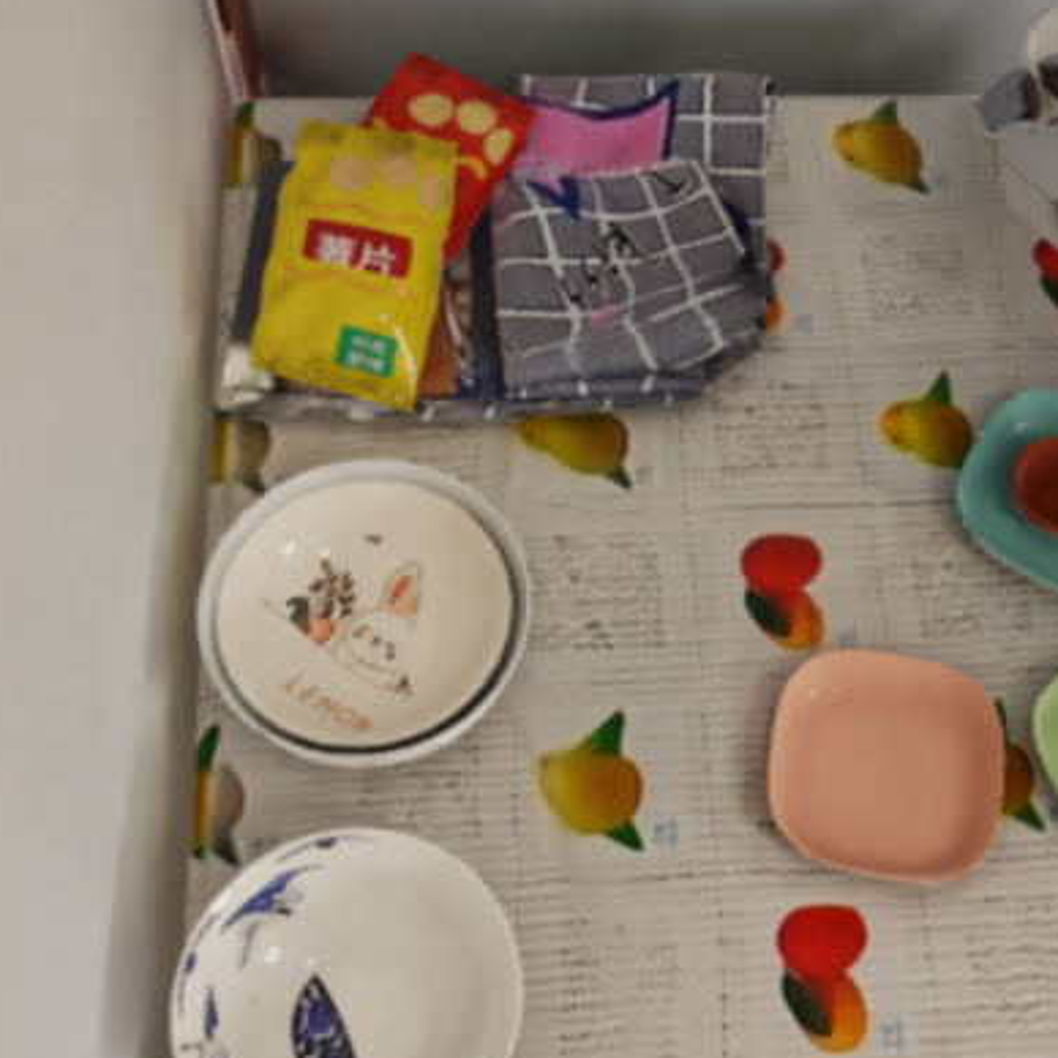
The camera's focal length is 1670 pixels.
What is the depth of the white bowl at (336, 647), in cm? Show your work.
True span ≈ 18.0 cm
Edge pixels: (215, 613), (509, 613)
Span in pixels = 509 − 215 = 294 px
Depth = focal length × true span / span in pixels = 1670 × 18.0 / 294 = 102.2 cm
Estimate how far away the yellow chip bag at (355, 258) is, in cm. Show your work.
True span ≈ 18.1 cm
Edge pixels: (331, 389), (380, 131)
Span in pixels = √((380 − 331)² + (389 − 131)²) = 263 px
Depth = focal length × true span / span in pixels = 1670 × 18.1 / 263 = 114.9 cm
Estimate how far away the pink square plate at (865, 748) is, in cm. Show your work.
True span ≈ 14.6 cm
Edge pixels: (769, 749), (1003, 782)
Span in pixels = √((1003 − 769)² + (782 − 749)²) = 236 px
Depth = focal length × true span / span in pixels = 1670 × 14.6 / 236 = 103.3 cm
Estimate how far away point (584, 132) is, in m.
1.255
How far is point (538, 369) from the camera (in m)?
1.156
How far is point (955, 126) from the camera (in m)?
1.336
